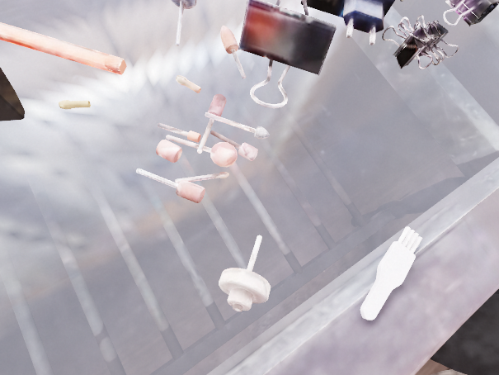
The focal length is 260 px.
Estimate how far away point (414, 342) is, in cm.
14.7
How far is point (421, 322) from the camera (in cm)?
15.0
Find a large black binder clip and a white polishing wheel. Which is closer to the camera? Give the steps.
Large black binder clip: at (300, 37), depth ≈ 17.8 cm
White polishing wheel: at (257, 289), depth ≈ 12.0 cm
Depths: 12.0 < 17.8
Answer: white polishing wheel
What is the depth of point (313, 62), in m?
0.185
